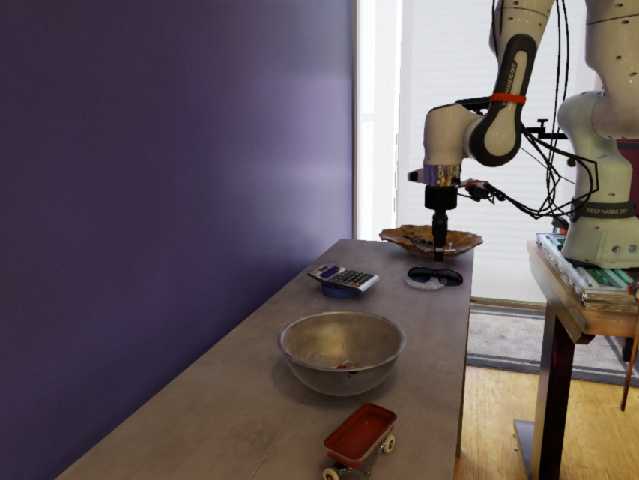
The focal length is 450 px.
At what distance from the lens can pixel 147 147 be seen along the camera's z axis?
66.0 cm

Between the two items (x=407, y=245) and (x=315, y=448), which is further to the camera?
(x=407, y=245)

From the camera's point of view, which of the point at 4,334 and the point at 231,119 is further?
the point at 231,119

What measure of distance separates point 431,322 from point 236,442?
47.4cm

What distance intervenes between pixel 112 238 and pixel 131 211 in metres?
0.050

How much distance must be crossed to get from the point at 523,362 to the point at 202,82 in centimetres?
200.5

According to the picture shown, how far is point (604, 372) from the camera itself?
2054mm

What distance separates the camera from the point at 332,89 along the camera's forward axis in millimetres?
1502

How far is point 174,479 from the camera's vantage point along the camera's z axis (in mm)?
532

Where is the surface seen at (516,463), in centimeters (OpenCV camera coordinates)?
(67.9, 76.8, 154.5)

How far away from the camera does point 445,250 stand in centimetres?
131.5

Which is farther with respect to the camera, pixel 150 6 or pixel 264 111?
pixel 264 111

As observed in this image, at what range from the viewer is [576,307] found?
0.906 m

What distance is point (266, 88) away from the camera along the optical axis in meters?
1.023

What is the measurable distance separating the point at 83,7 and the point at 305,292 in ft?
2.385

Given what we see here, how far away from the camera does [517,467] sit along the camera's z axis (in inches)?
60.05

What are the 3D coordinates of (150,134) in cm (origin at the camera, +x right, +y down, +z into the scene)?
(-24.7, -15.4, 66.3)
